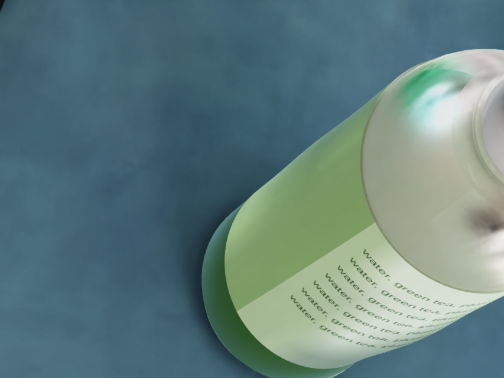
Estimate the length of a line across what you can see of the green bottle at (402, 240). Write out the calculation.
True span ≈ 6.0 cm
Edge pixels: (331, 129), (454, 321)
Span in the image = √((454 - 331)² + (321 - 129)²) = 228 px
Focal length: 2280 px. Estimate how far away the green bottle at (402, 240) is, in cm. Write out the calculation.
Depth = focal length × true span / span in the image = 2280 × 6.0 / 228 = 60.0 cm
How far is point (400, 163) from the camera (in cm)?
55.0
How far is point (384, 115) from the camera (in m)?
0.562
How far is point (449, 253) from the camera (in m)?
0.552
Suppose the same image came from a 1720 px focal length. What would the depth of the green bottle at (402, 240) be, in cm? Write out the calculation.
Depth = focal length × true span / span in the image = 1720 × 6.0 / 228 = 45.3 cm
